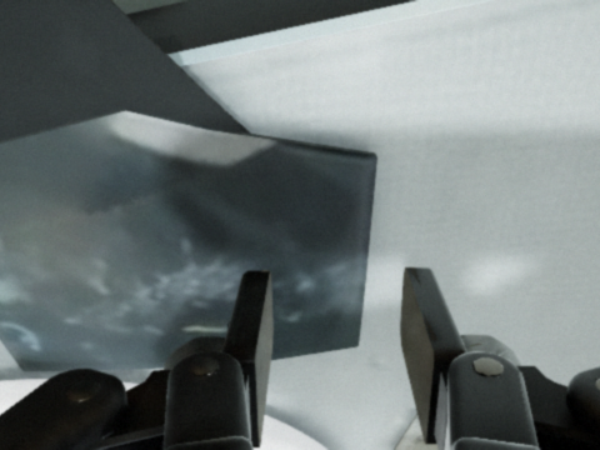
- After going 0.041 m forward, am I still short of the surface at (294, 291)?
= Nope.
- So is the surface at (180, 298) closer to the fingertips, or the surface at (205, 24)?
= surface at (180, 298)
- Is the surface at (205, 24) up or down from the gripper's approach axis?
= up
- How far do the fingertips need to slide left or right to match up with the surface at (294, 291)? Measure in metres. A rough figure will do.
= 0.01 to the left
